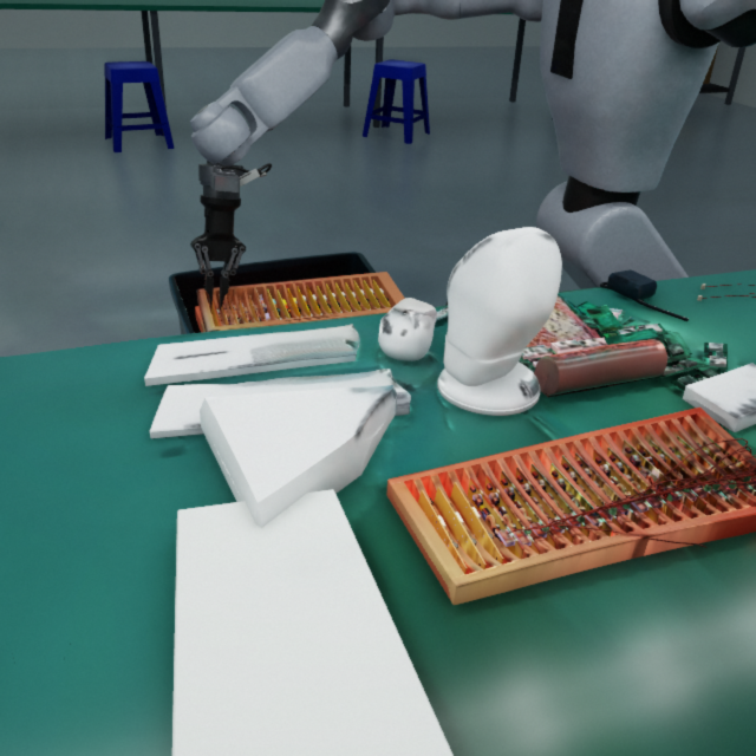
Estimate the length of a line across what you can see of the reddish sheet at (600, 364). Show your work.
True size ~ 5.2 cm
Edge pixels: (597, 346), (604, 387)
Apparent size = sqrt((604 - 597)**2 + (387 - 346)**2) = 42 px
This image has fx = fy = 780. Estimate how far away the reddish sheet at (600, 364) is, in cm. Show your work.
Depth = focal length * true size / apparent size = 780 * 5.2 / 42 = 96.6 cm
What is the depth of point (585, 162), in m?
1.27
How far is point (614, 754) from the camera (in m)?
0.54
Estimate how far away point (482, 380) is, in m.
0.91
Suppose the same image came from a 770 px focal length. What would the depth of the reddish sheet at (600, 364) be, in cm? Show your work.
Depth = focal length * true size / apparent size = 770 * 5.2 / 42 = 95.3 cm
